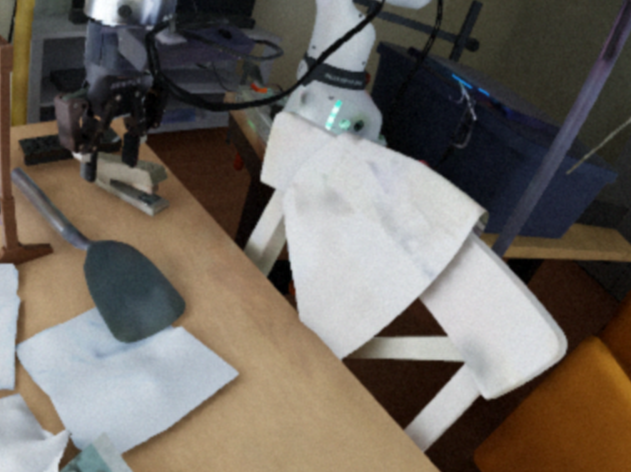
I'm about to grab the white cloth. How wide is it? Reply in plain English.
Edge to edge, the white cloth spans 20.7 centimeters.

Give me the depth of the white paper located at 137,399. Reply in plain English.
Measured from the camera, the white paper located at 137,399 is 38.9 centimeters away.

